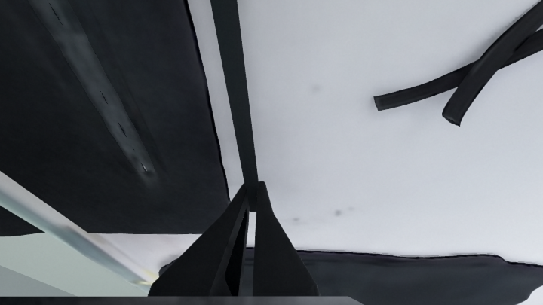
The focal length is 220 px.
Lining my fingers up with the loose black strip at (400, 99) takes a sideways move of 7.7 cm to the right.
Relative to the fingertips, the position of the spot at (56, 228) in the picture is lower.
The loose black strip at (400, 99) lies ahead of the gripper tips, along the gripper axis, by 1.6 cm.
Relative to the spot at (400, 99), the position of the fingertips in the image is lower.
